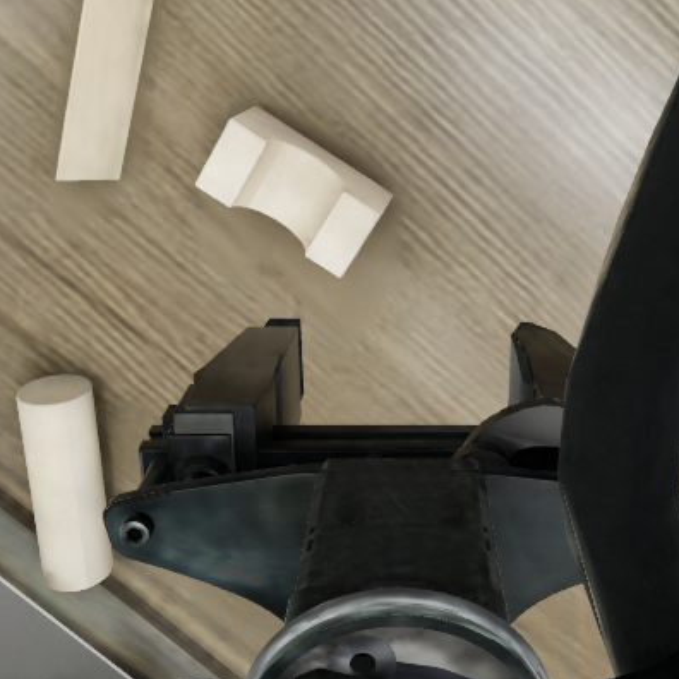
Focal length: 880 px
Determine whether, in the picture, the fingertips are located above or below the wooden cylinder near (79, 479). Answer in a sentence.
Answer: In the picture, the fingertips are above the wooden cylinder near (79, 479).
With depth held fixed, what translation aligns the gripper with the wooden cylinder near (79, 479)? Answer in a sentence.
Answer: The in-plane displacement between the gripper axis and the wooden cylinder near (79, 479) amounts to 136 mm to the left and 106 mm down.
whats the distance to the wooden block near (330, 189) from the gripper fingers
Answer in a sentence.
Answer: The distance from the fingertips to the wooden block near (330, 189) is 117 mm.
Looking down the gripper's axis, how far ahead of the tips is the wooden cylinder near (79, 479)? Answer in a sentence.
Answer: To be level with the wooden cylinder near (79, 479), the gripper must still advance 125 mm.
